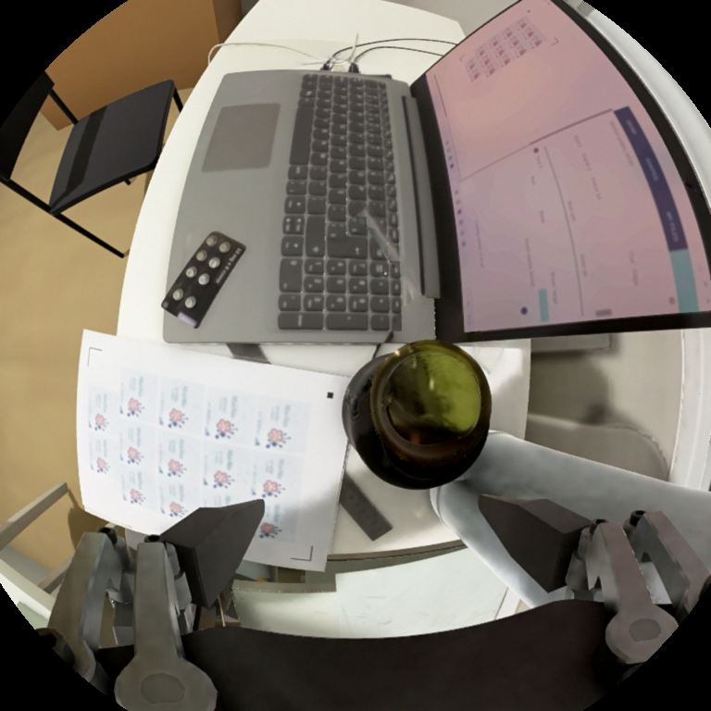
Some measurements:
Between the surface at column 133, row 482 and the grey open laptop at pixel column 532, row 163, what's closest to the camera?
The grey open laptop at pixel column 532, row 163

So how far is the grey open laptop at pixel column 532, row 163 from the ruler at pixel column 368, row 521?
Approximately 13.8 inches

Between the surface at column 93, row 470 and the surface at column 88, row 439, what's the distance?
Approximately 1.4 inches

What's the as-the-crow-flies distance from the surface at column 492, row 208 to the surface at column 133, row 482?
Approximately 16.7 inches

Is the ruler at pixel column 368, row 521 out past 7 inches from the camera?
Yes

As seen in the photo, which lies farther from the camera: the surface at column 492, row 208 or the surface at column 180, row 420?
The surface at column 180, row 420

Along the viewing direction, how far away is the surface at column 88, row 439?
Approximately 8.3 inches

